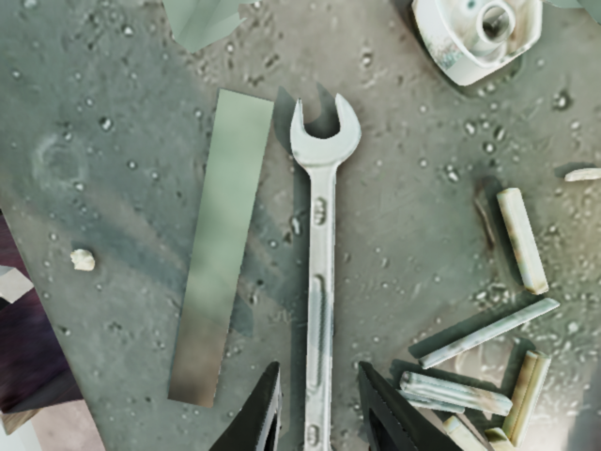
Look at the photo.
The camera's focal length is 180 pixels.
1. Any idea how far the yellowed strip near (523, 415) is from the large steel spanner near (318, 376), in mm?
Approximately 103 mm
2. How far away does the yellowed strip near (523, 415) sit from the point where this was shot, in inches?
Approximately 3.4 in
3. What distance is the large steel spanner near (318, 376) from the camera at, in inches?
Approximately 3.2 in
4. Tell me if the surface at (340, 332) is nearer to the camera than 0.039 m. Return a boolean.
False
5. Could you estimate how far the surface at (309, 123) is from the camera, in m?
Approximately 0.076 m
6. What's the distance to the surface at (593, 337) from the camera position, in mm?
Approximately 87 mm
